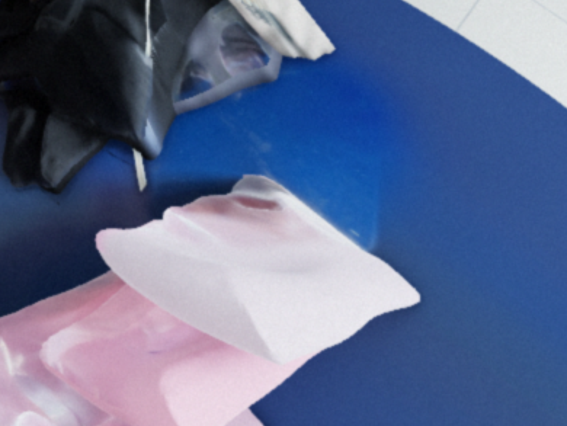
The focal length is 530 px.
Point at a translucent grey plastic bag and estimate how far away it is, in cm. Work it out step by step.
Pixel: (227, 41)
Edge pixels: (174, 107), (256, 32)
Apparent size = √((256 - 174)² + (107 - 32)²) = 111 px
True size ≈ 13.0 cm
Distance from the camera = focal length × true size / apparent size = 530 × 13.0 / 111 = 62.1 cm
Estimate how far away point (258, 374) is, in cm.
34.4
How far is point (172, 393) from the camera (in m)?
0.279
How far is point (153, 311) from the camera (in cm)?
37.0
